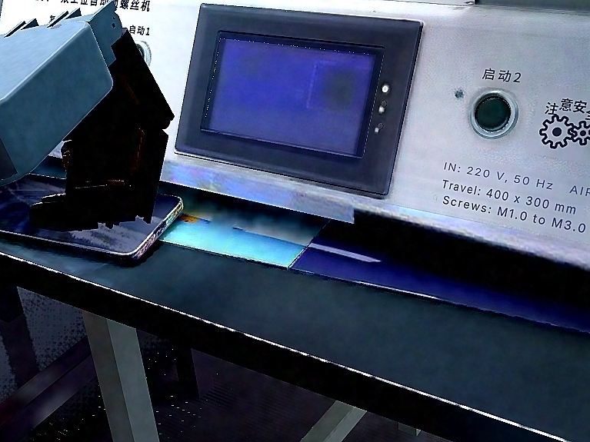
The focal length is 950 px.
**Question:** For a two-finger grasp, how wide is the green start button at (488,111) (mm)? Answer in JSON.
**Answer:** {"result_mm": 17}

